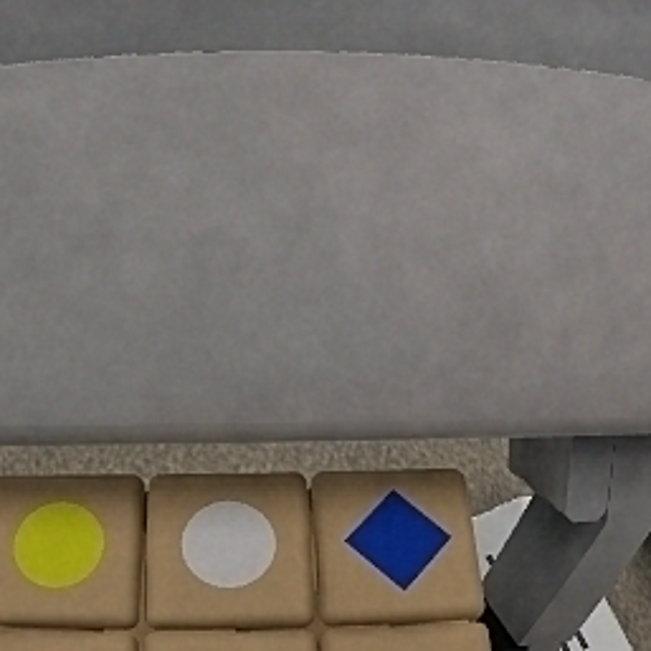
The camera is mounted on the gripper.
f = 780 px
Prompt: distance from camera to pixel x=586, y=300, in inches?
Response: 3.1

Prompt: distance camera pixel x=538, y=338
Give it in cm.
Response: 7.7

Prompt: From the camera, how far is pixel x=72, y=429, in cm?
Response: 7.3

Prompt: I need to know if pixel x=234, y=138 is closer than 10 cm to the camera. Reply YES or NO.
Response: YES

